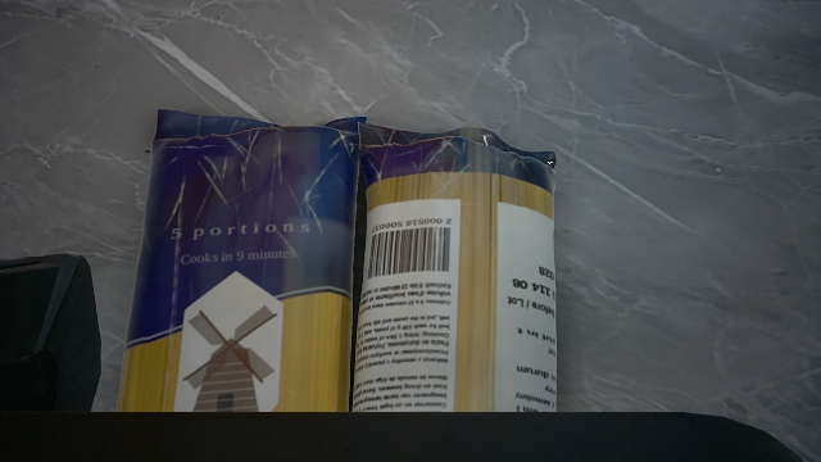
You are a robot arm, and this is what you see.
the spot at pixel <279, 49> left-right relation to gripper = left
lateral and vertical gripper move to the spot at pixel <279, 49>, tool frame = 0.067 m left, 0.032 m down
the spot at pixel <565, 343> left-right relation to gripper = right
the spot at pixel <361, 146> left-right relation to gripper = left
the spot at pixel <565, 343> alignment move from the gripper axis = 0.045 m right, 0.112 m down
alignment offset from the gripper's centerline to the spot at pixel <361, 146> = 0.028 m left, 0.054 m down
